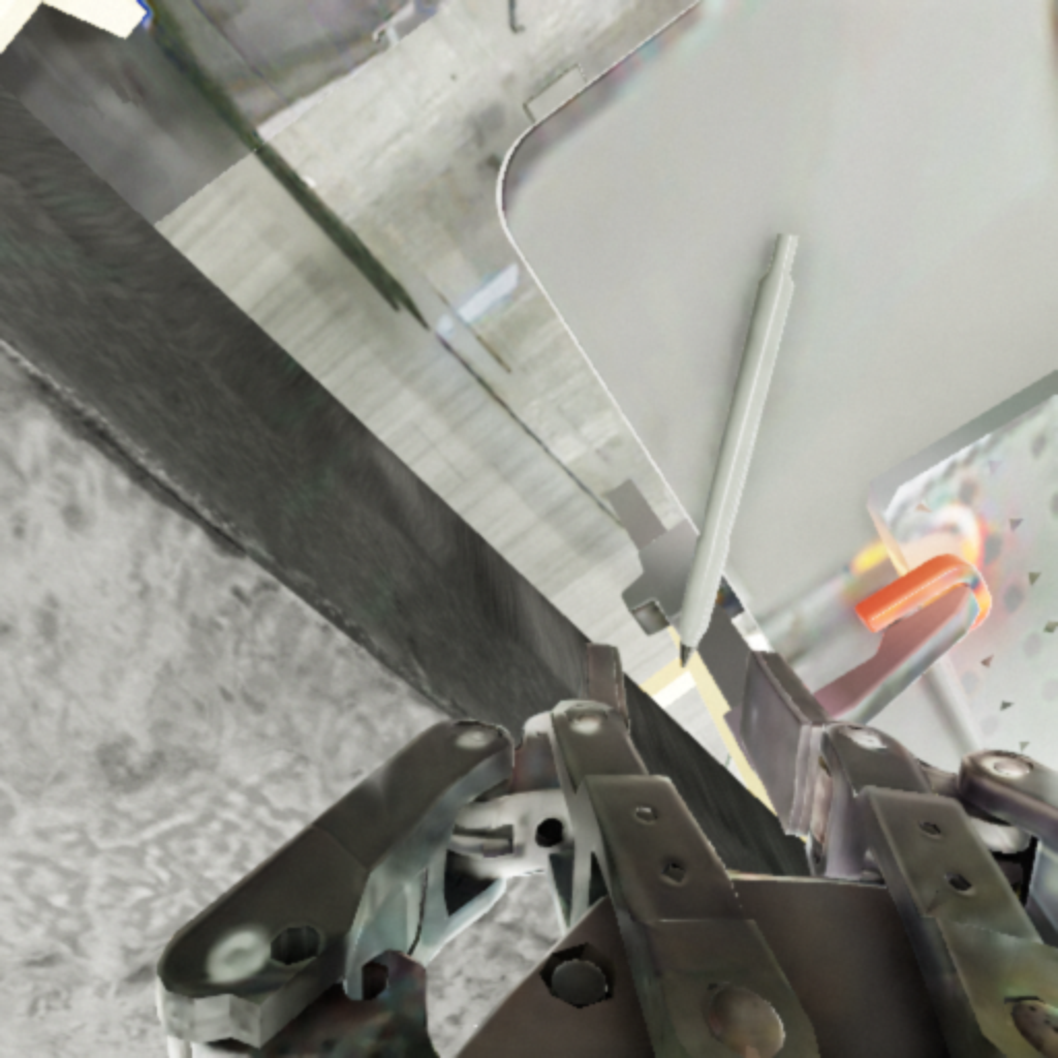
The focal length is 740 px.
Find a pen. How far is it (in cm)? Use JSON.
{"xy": [740, 428], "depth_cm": 22.7}
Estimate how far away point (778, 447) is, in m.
0.24
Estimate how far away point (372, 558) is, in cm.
23.9
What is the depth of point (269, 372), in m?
0.27
